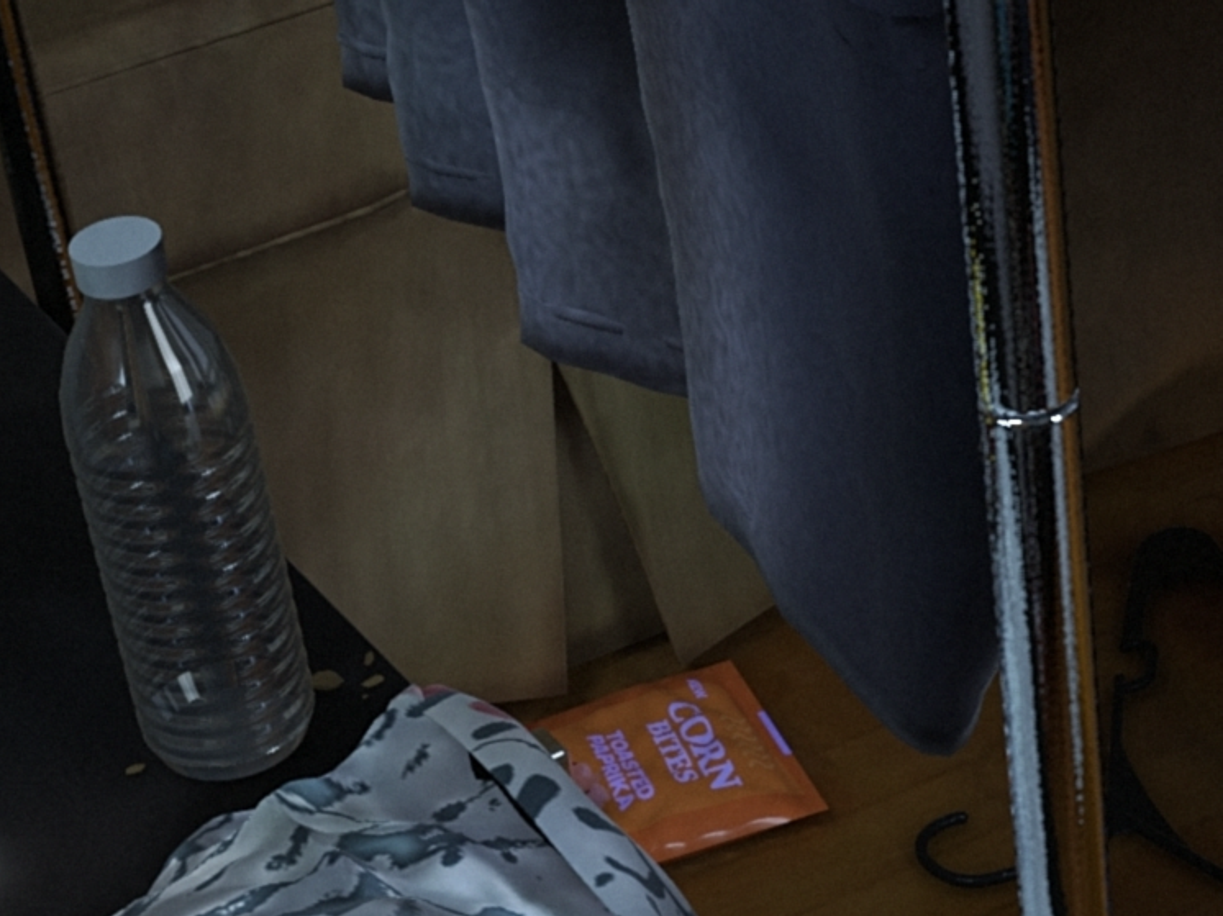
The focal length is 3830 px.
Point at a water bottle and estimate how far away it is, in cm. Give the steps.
Pixel: (184, 566)
Edge pixels: (95, 551), (273, 509)
Span in pixels = √((273 − 95)² + (551 − 509)²) = 183 px
Actual span ≈ 6.0 cm
Distance = focal length × actual span / span in pixels = 3830 × 6.0 / 183 = 125.6 cm
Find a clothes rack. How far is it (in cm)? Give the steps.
Pixel: (1007, 58)
Edge pixels: (996, 632), (1094, 625)
Span in pixels = √((1094 − 996)² + (632 − 625)²) = 98 px
Actual span ≈ 2.3 cm
Distance = focal length × actual span / span in pixels = 3830 × 2.3 / 98 = 89.9 cm
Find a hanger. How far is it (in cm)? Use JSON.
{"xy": [1159, 557], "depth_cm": 205.5}
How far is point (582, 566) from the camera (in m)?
2.023
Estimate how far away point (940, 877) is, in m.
1.878
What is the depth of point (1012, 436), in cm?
88.7
